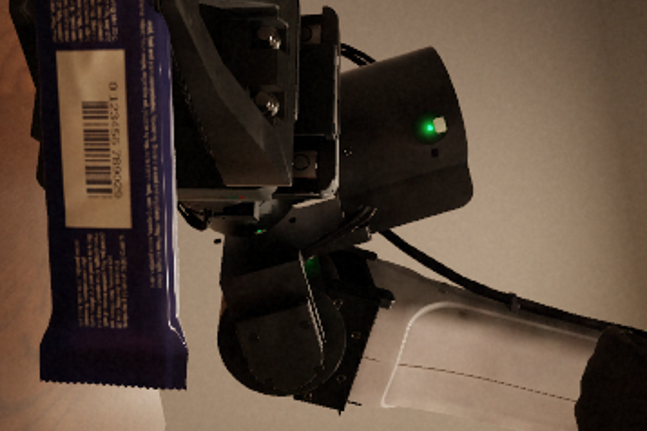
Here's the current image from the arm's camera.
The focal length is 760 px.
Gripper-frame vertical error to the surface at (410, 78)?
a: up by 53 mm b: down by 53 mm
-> b: down by 53 mm
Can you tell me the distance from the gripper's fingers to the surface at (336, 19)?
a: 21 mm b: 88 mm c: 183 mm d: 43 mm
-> c: 183 mm
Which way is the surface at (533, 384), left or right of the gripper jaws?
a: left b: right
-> b: right
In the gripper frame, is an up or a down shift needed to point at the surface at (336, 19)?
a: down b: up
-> a: down
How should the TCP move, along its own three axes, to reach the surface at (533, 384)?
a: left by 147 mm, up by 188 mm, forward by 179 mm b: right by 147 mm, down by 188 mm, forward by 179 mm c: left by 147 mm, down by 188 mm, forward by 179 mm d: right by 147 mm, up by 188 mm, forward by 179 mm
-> b: right by 147 mm, down by 188 mm, forward by 179 mm
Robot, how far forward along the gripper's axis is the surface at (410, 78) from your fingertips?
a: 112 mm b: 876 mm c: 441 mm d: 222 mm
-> d: 222 mm
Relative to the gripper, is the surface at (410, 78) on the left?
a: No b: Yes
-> a: No
